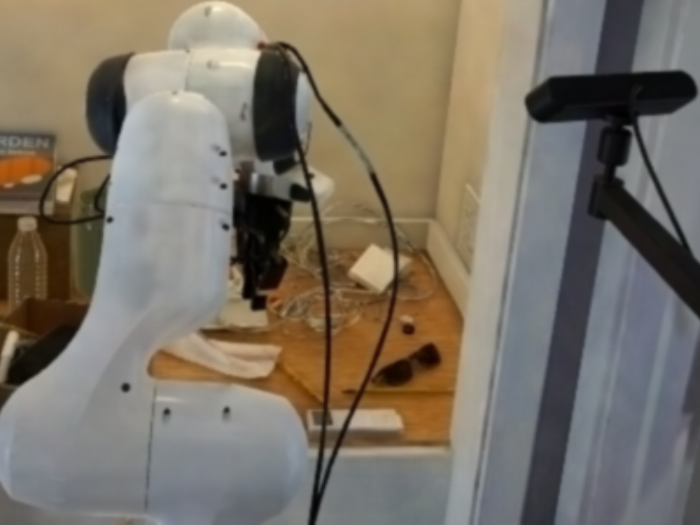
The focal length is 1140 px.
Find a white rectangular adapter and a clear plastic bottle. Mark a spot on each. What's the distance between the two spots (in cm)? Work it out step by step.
White rectangular adapter: pixel (380, 277), depth ≈ 199.0 cm
Clear plastic bottle: pixel (27, 254), depth ≈ 176.4 cm
Difference across the image ≈ 57.3 cm
Depth difference = 199.0 - 176.4 = 22.6 cm
Distance = √(difference across the image² + depth difference²) = √(57.3² + 22.6²) = 61.6 cm
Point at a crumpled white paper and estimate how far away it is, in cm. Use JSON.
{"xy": [244, 366], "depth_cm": 174.2}
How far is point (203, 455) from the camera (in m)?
0.89
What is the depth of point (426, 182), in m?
2.15
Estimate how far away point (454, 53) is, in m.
2.07
